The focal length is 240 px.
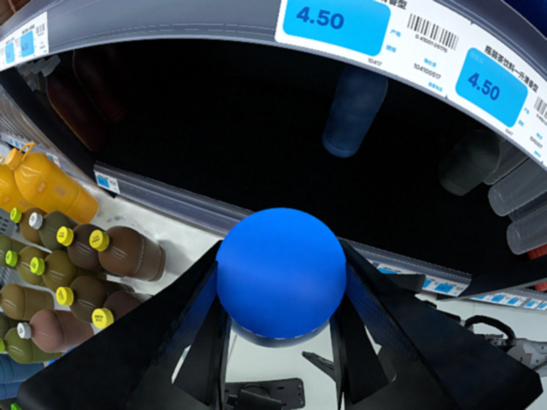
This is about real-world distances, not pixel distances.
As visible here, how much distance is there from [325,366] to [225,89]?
599 mm

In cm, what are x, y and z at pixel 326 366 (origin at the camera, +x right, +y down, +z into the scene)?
(5.0, 15.3, 18.5)

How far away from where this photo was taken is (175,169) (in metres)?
0.448

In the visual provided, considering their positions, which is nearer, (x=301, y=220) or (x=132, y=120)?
(x=301, y=220)

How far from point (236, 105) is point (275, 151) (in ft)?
0.541

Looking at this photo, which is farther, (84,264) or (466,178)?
(466,178)

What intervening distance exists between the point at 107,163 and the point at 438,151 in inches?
31.88

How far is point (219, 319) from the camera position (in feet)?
0.242

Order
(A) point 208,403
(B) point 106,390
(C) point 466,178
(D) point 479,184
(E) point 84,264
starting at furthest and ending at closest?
(D) point 479,184 → (C) point 466,178 → (E) point 84,264 → (A) point 208,403 → (B) point 106,390

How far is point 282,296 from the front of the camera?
0.214ft

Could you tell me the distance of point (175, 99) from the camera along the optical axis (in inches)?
20.92

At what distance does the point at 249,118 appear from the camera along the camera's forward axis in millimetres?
505

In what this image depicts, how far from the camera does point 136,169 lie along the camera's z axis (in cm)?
44.7

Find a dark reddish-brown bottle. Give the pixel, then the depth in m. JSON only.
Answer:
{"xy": [94, 131], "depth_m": 0.415}

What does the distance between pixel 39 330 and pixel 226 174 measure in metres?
0.506

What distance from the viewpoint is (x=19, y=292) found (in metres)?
0.293

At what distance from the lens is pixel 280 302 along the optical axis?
65 mm

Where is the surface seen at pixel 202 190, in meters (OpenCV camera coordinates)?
(-0.134, -0.028, 0.432)
